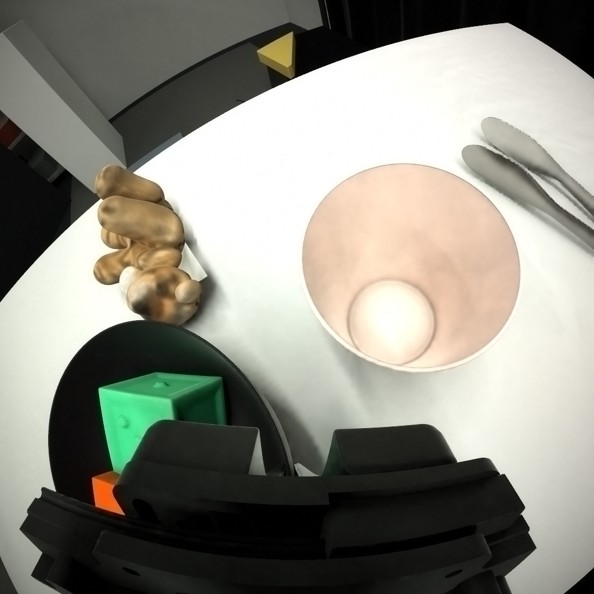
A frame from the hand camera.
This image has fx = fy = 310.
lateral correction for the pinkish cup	right
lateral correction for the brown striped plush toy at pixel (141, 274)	left
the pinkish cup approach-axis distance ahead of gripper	64 millimeters
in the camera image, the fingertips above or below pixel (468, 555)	above
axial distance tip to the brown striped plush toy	89 millimeters
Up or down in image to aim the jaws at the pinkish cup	up
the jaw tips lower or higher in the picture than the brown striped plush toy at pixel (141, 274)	lower
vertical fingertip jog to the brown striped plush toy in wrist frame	82 millimeters up
